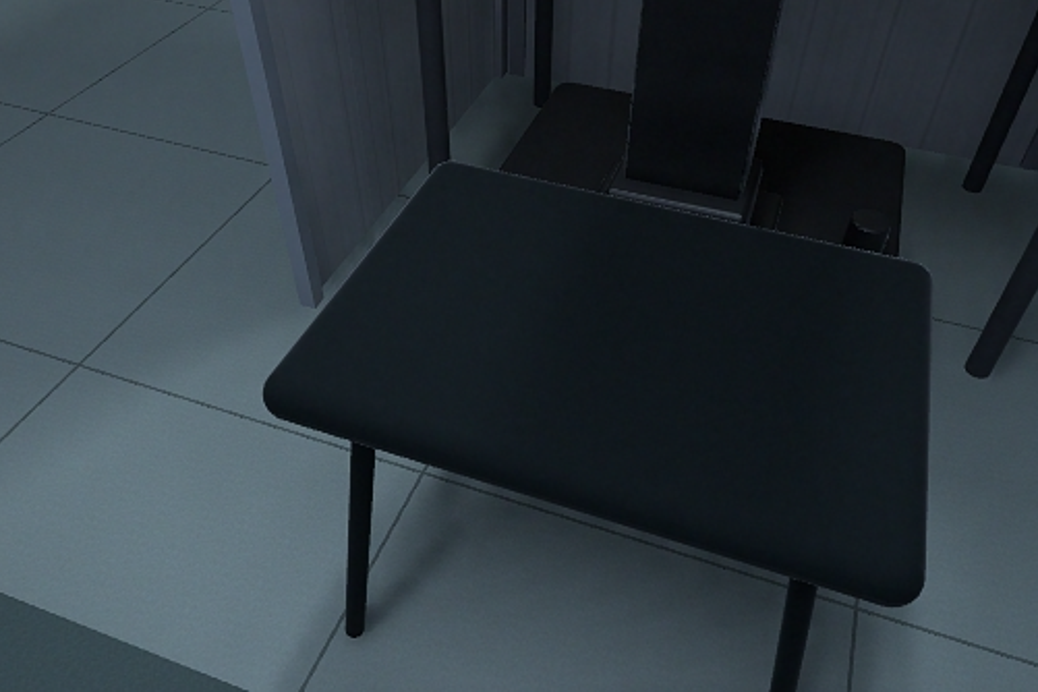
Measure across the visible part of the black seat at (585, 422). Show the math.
True size ≈ 55.1 cm
Endpoints: (265, 381), (927, 467)
Size in pixels = √((927 − 265)² + (467 − 381)²) = 668 px
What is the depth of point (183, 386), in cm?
133.1
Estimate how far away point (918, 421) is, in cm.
71.8
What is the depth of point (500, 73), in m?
2.038
